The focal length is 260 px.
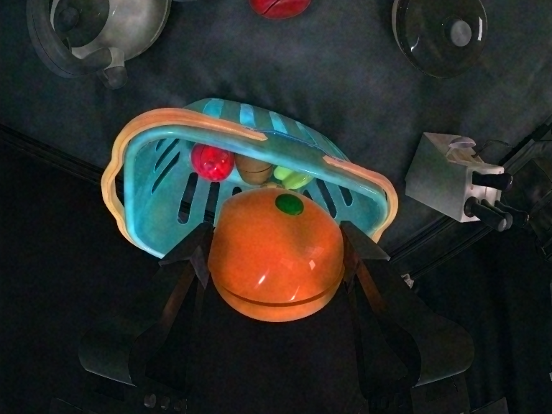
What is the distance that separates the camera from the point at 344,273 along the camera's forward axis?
0.354 ft

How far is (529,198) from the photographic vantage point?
0.946 feet

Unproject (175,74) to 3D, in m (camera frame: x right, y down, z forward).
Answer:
(-0.109, -0.144, 0.237)

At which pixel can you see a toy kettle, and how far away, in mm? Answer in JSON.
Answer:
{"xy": [123, 18], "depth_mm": 138}

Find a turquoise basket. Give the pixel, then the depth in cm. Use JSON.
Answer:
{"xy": [203, 123], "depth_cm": 15.3}

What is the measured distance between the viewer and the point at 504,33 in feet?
0.577

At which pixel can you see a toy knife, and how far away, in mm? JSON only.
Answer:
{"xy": [505, 183], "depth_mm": 170}

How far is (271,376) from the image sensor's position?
314 millimetres

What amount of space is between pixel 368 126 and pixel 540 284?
57.7cm

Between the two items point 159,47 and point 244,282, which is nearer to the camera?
point 244,282

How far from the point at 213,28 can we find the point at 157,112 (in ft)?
0.426

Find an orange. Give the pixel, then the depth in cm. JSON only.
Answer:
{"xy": [250, 248], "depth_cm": 8.3}

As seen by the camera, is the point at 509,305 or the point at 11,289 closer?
the point at 11,289

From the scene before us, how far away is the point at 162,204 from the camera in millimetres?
280

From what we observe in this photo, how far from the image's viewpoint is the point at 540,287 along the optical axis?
1.119 feet

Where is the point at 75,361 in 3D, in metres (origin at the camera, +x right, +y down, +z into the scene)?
(-0.223, 0.172, 0.184)

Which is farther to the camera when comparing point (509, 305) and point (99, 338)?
point (509, 305)

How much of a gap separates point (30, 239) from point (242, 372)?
33.7cm

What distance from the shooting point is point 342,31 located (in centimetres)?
21.1

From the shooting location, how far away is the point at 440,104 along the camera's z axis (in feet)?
0.882

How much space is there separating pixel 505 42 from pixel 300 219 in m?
0.377
